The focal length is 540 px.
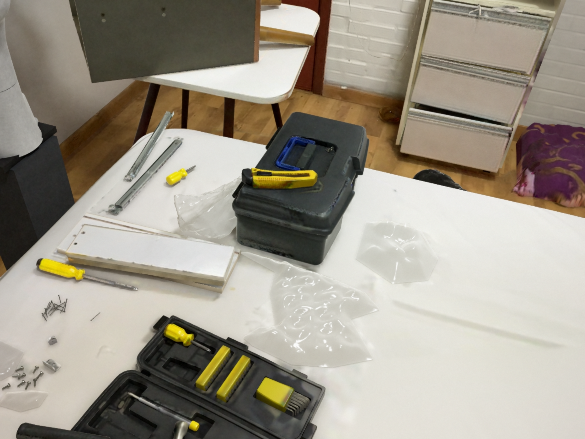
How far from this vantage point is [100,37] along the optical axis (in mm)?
1343

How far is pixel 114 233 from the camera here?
1.047 meters

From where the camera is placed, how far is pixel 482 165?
2.386m

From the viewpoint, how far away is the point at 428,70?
2234 mm

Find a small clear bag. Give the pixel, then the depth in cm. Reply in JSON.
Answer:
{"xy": [29, 401], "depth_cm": 82.5}

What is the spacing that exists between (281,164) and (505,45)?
1.397 metres

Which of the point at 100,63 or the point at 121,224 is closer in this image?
the point at 121,224

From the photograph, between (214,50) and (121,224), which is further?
(214,50)

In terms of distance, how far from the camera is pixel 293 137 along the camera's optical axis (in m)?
1.182

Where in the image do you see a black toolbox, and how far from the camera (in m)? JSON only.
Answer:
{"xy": [305, 235], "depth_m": 1.033}

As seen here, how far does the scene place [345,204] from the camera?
1072 mm

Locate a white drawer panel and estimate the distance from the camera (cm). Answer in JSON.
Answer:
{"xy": [114, 250], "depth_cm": 101.5}

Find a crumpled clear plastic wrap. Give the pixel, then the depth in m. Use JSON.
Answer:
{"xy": [328, 332], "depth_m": 0.945}

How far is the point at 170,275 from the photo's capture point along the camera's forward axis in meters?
1.014

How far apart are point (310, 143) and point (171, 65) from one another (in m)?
0.536

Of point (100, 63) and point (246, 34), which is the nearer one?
point (100, 63)

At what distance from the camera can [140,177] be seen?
1.247m

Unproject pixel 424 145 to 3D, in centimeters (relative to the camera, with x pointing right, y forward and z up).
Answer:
(58.8, 240.8, 33.1)

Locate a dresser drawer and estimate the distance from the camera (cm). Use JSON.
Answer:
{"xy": [512, 51], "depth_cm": 208.2}

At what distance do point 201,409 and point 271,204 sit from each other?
1.266 ft

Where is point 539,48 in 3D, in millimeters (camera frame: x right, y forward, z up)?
(936, 2044, 647)

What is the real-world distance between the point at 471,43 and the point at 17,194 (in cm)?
172.4
